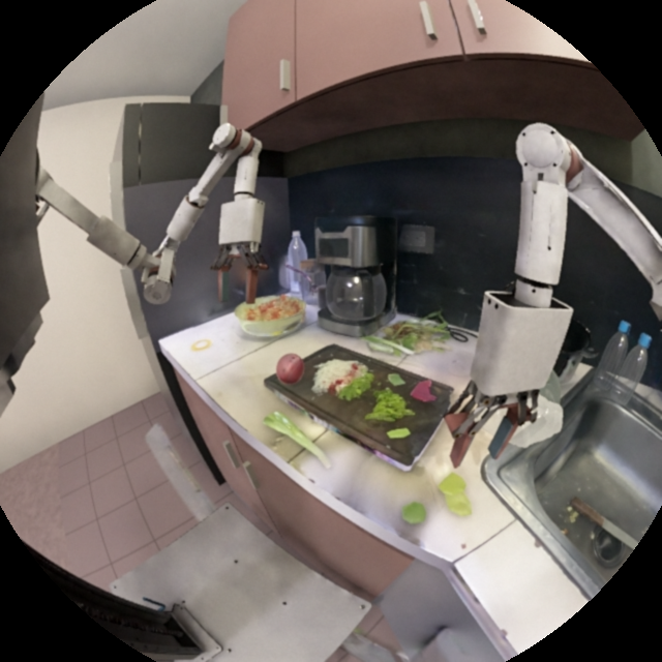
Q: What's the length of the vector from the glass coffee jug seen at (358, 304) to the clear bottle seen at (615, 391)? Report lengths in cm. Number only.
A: 71.3
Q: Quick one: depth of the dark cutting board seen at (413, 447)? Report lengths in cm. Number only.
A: 32.8
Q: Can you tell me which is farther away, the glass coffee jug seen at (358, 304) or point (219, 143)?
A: glass coffee jug seen at (358, 304)
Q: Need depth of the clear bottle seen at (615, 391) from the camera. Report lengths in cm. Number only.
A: 32.1
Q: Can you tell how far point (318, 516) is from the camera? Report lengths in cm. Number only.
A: 35.8
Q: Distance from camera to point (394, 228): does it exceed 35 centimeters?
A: Yes.
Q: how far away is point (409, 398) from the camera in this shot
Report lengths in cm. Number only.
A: 42.7
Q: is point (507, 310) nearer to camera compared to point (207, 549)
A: Yes.
